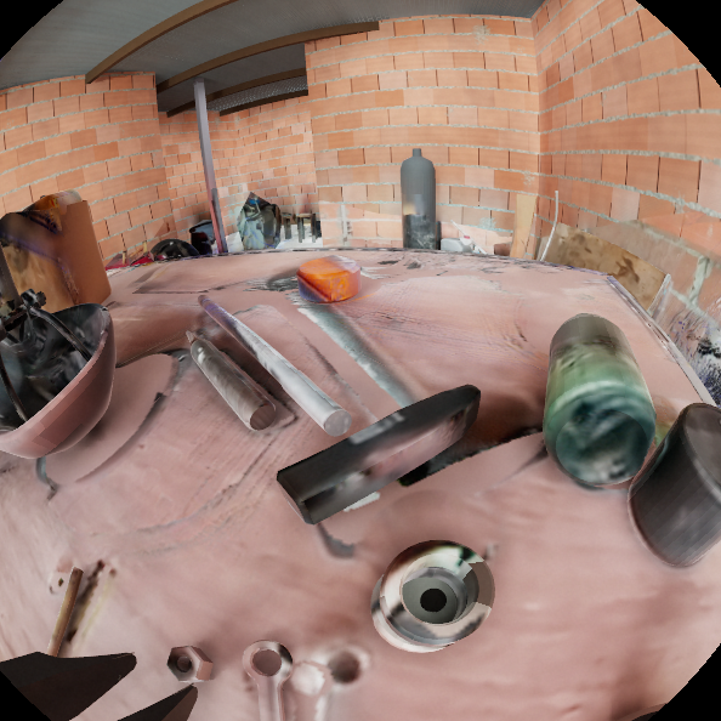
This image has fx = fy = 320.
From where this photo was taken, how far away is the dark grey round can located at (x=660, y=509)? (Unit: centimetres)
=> In camera coordinates, the dark grey round can located at (x=660, y=509) has a depth of 8.4 centimetres.
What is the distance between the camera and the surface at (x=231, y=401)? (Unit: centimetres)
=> The scene depth at the surface at (x=231, y=401) is 17.7 centimetres.
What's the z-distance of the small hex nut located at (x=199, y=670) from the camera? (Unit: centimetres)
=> In camera coordinates, the small hex nut located at (x=199, y=670) has a depth of 6.1 centimetres.
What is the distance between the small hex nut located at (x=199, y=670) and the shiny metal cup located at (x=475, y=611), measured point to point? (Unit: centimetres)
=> The small hex nut located at (x=199, y=670) and the shiny metal cup located at (x=475, y=611) sit about 9.4 centimetres from each other.
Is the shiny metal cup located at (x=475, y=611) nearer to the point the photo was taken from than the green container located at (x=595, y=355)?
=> yes
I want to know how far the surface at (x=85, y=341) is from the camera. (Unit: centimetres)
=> From the look of it, the surface at (x=85, y=341) is 18.9 centimetres from the camera.
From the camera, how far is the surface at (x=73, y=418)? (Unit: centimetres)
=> The depth of the surface at (x=73, y=418) is 13.6 centimetres.
